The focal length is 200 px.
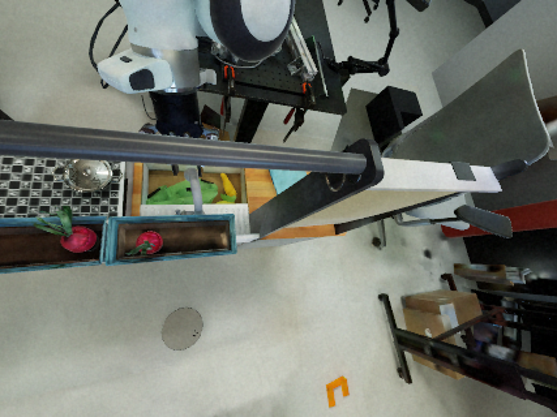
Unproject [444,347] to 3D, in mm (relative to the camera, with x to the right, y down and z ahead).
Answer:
(867, 737, 1141)

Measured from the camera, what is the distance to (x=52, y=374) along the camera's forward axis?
30.38 inches

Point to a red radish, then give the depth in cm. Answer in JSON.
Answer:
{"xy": [153, 241], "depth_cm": 41.4}

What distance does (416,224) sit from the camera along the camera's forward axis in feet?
3.50

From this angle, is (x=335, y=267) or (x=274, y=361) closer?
(x=274, y=361)

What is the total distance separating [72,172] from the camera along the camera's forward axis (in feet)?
1.50

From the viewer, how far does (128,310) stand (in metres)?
0.92

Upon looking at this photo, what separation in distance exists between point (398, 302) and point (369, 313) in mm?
284

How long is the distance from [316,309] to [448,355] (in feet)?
2.28

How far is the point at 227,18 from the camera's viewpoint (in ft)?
0.69

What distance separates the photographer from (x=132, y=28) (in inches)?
9.28

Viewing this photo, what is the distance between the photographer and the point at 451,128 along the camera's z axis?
890 mm

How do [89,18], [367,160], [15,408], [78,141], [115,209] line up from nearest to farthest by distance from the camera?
[78,141] → [367,160] → [115,209] → [15,408] → [89,18]

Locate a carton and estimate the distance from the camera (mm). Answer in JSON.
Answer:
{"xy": [440, 299], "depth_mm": 1474}

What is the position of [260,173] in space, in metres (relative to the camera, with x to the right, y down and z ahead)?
(-0.074, -0.127, 0.741)

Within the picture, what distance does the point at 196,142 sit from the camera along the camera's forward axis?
155mm

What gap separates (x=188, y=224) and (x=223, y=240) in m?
0.10

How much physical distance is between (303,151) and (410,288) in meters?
1.88

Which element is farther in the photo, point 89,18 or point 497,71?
point 89,18
